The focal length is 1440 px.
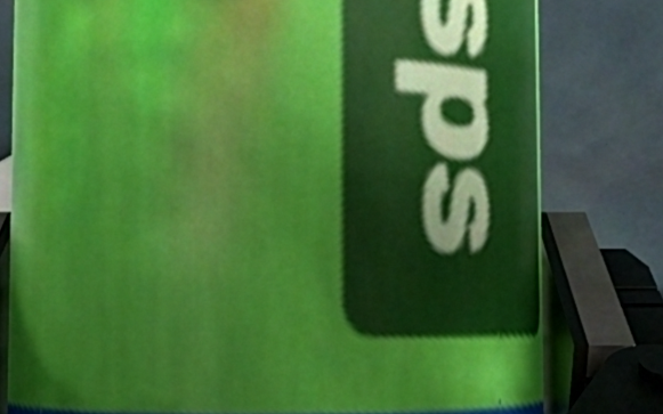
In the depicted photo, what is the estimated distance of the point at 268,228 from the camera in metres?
0.150

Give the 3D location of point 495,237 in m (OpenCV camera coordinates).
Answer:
(0.018, 0.003, 0.162)

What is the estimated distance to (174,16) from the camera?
0.153 metres

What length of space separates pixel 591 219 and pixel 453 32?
0.341 metres

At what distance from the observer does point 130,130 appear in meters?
0.154

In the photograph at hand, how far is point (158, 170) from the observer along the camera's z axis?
0.152m

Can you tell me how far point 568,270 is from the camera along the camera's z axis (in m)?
0.170

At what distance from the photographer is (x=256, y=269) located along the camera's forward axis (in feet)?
0.491

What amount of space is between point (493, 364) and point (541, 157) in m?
0.315

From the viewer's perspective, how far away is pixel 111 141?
15.5 centimetres

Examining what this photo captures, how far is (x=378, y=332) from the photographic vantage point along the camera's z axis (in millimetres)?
151

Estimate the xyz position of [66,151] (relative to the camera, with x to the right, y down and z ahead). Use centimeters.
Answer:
(-2.9, -0.6, 15.9)

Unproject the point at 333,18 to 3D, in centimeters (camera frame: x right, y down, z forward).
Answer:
(0.0, -2.0, 15.2)

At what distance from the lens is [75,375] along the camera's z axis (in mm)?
156
